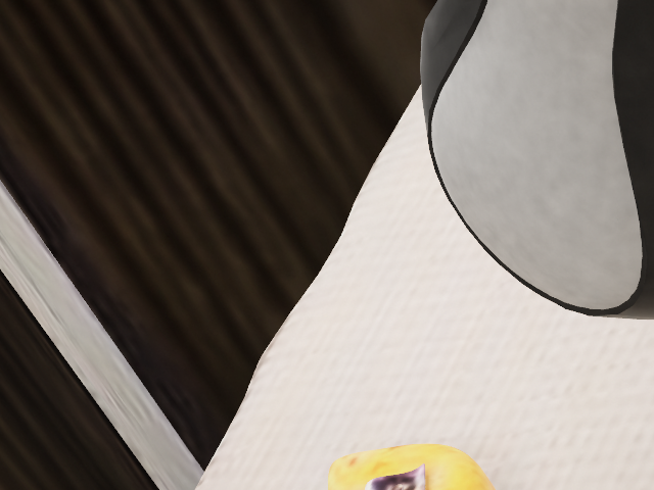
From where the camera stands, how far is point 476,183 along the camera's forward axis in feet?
2.02

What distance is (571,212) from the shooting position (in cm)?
59.8

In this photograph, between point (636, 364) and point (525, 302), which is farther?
point (525, 302)

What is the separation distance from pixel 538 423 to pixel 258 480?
149mm

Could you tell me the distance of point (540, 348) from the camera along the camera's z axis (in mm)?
1227

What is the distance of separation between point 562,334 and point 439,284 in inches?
4.02

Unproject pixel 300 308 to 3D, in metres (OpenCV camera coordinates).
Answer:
(-0.013, 0.033, 1.358)

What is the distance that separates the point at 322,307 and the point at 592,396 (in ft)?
0.69

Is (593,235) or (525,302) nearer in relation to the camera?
(593,235)

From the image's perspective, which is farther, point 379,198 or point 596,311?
point 379,198

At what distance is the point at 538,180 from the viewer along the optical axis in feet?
1.96

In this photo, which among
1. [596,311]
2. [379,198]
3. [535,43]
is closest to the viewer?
[535,43]

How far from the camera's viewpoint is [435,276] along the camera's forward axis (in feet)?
4.33

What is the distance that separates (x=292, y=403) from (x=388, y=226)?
0.13 metres

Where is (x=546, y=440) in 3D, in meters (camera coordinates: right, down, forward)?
(0.096, 0.086, 1.170)

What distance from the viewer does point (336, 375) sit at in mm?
1293

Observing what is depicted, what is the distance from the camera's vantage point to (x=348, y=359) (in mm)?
1299

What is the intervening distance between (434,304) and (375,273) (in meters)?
0.06

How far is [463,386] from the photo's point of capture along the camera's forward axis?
1.23 m

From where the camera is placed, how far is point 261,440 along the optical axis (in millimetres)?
1281

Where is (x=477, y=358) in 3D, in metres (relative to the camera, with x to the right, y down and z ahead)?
(0.070, 0.053, 1.245)

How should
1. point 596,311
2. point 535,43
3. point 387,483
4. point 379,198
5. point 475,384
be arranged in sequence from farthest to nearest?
1. point 379,198
2. point 475,384
3. point 387,483
4. point 596,311
5. point 535,43

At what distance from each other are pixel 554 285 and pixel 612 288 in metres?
0.02
